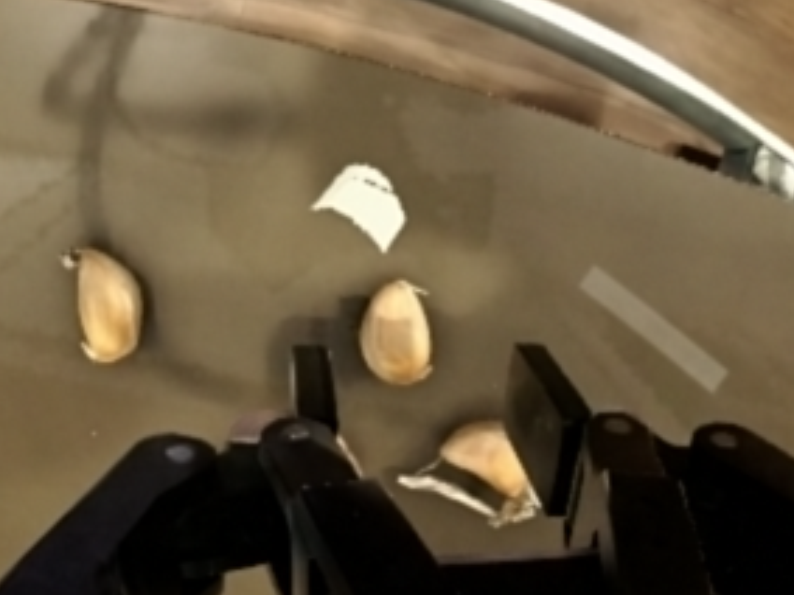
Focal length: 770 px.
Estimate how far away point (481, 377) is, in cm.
23.1
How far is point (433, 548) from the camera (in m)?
0.254
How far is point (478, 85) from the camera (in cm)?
107.1
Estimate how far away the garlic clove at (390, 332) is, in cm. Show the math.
True span ≈ 2.8 cm
Opposite edges: (381, 289), (401, 384)
Apparent span = √((401 − 381)² + (384 − 289)²) = 97 px
Distance from the camera = focal length × true span / apparent span = 770 × 2.8 / 97 = 22.2 cm
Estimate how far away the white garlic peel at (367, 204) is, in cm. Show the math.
True span ≈ 2.3 cm
Opposite edges: (333, 184), (402, 224)
Apparent span = √((402 − 333)² + (224 − 184)²) = 80 px
Distance from the camera = focal length × true span / apparent span = 770 × 2.3 / 80 = 22.1 cm
